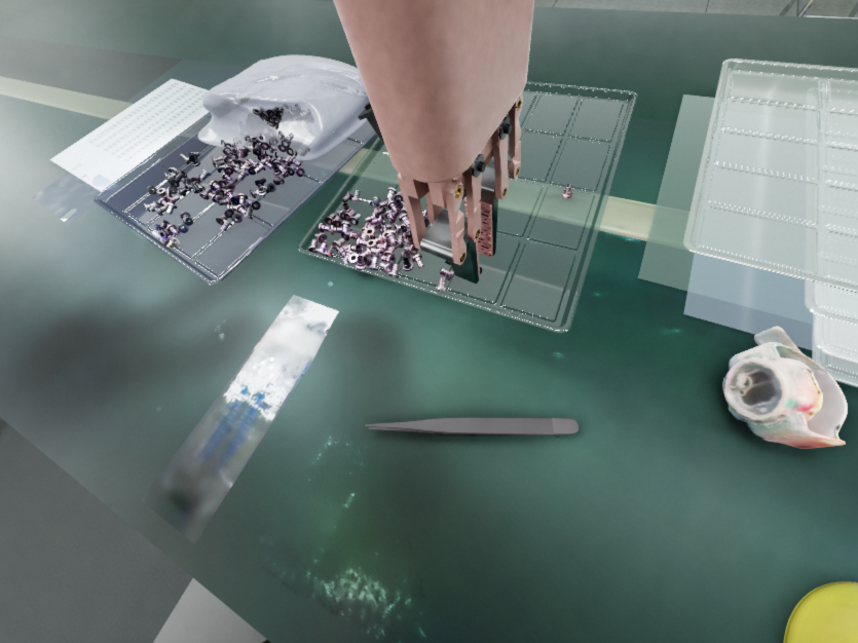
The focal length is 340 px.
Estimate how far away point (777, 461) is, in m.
0.197
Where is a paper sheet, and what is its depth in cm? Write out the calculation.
Location: (171, 102)
Opposite edges: (75, 175), (204, 89)
Apparent span = sqrt((204 - 75)^2 + (175 - 89)^2) = 155 px
Real span ≈ 20.9 cm
Distance from the camera = focal length * real span / apparent span = 340 * 20.9 / 155 = 45.8 cm
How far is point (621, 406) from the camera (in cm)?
22.3
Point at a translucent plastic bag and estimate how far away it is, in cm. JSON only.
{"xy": [309, 121], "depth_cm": 35.9}
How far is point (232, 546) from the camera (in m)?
0.214
